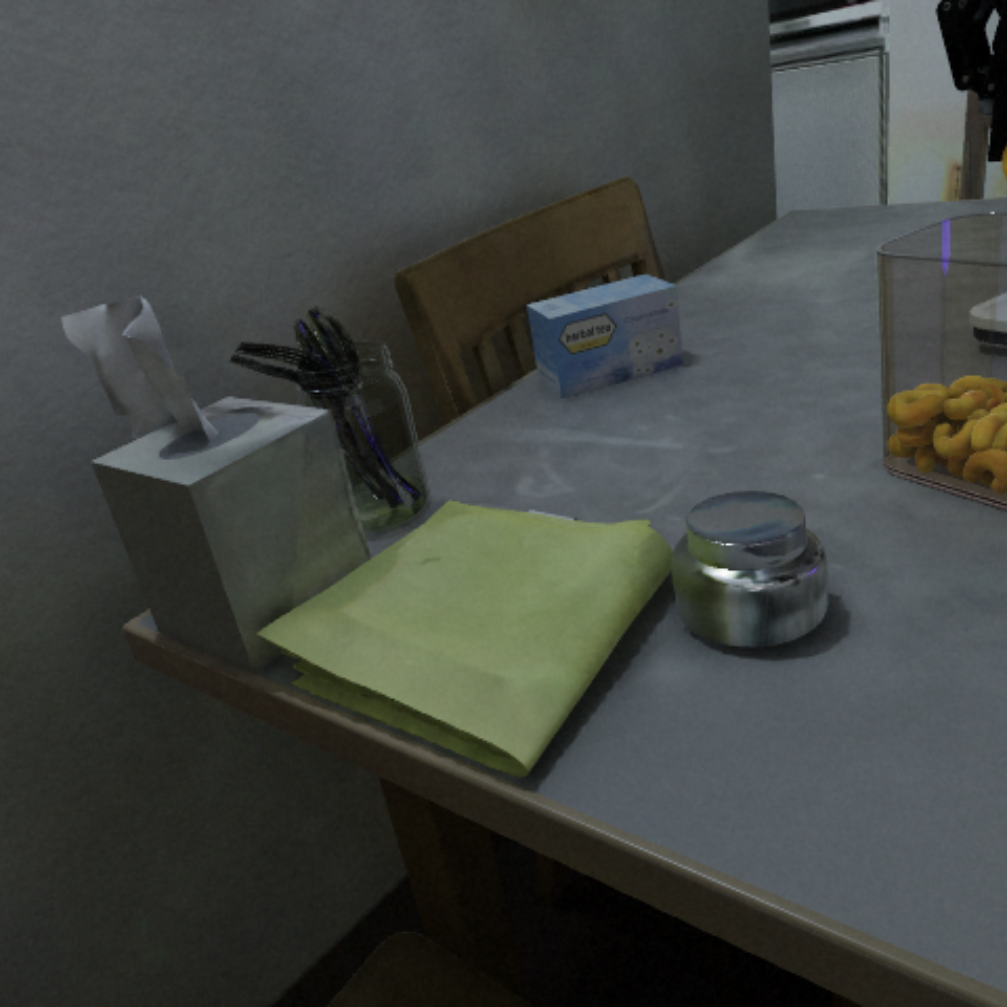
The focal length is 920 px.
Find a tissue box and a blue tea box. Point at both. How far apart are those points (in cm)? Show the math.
Tissue box: at (244, 473), depth: about 52.9 cm
Blue tea box: at (630, 324), depth: about 86.1 cm
Offset in the image plane: about 32.7 cm
Depth offset = 86.1 - 52.9 = 33.2 cm
Straight-line distance = sqrt(offset in the image plane^2 + depth offset^2) = sqrt(32.7^2 + 33.2^2) = 46.6 cm
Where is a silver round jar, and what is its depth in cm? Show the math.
Position in the image: (726, 611)
Edge pixels: (675, 592), (828, 584)
Span in pixels = sqrt((828 - 675)^2 + (592 - 584)^2) = 153 px
Actual span: about 7.8 cm
Depth = focal length * actual span / span in pixels = 920 * 7.8 / 153 = 46.9 cm
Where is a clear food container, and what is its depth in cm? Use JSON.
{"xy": [989, 336], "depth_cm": 51.9}
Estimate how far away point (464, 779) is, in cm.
44.5
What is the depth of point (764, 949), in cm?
35.8
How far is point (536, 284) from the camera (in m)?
1.06
